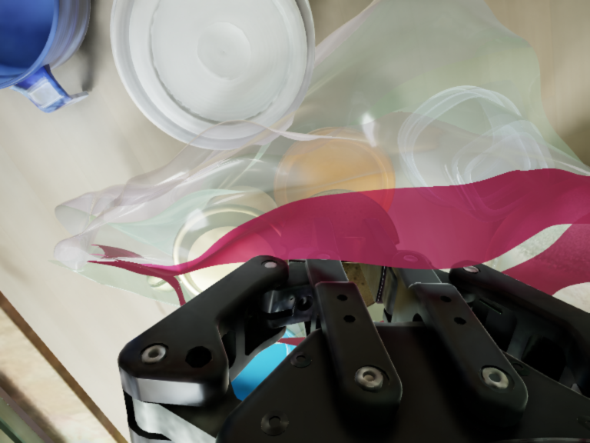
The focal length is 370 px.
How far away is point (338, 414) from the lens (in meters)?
0.071

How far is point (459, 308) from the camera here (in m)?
0.095

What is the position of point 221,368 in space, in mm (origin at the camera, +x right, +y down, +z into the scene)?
(-15, 31, 77)

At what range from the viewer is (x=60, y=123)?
0.824ft

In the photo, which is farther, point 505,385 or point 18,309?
point 18,309

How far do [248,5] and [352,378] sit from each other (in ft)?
0.503

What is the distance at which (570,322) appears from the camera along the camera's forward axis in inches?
3.85

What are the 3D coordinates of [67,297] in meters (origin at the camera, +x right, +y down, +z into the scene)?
(-0.191, 0.064, 0.311)

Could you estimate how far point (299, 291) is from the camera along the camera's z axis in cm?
12.0

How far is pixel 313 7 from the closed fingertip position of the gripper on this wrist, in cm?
14.9

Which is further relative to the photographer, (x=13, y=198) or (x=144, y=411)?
(x=13, y=198)

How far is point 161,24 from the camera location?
0.500 ft

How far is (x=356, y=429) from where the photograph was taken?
2.69 inches

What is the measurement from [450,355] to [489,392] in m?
0.012

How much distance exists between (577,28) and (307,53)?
185mm

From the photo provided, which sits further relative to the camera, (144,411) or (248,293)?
(248,293)

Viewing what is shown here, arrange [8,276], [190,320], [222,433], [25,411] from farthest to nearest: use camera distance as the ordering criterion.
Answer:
1. [25,411]
2. [8,276]
3. [190,320]
4. [222,433]

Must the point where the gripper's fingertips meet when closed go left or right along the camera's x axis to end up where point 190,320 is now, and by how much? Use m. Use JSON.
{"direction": "left", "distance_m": 0.048}

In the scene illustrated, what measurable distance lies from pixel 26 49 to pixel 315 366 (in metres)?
0.262

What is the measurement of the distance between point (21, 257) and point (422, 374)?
1.063 feet

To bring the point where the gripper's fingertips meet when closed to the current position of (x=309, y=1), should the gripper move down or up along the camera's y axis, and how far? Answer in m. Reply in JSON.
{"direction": "up", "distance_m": 0.141}

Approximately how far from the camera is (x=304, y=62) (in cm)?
17.4

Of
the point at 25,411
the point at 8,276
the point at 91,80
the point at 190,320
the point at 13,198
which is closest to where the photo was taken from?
the point at 190,320

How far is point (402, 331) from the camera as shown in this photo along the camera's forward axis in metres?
0.096

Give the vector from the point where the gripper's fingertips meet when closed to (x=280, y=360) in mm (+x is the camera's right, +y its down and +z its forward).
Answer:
(-35, 116, 158)

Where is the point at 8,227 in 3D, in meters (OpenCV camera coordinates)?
(-0.219, 0.004, 0.282)

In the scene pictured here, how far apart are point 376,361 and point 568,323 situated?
0.059m
